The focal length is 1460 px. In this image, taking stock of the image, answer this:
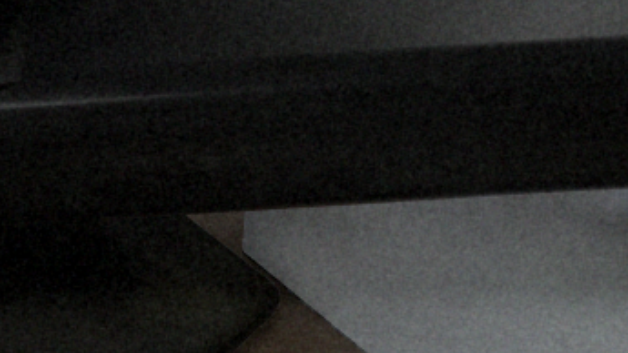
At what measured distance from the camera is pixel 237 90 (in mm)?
208

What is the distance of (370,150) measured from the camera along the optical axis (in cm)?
21.5

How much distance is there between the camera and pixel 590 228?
0.938 ft

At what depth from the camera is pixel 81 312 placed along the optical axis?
259 mm

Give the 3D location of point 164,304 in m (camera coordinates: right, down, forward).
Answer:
(-0.027, 0.023, 0.262)

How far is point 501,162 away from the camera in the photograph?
218mm

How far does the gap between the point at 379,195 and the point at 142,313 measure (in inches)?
2.29

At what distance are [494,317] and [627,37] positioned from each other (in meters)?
0.080

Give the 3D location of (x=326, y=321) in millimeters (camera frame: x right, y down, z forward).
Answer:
(2, 27, 268)

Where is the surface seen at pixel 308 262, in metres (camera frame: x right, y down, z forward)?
(-0.001, 0.016, 0.275)

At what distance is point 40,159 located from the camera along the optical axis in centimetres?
21.6

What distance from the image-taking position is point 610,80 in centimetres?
20.4

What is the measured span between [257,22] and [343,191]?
29mm

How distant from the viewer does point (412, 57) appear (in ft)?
0.679

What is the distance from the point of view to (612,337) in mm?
270
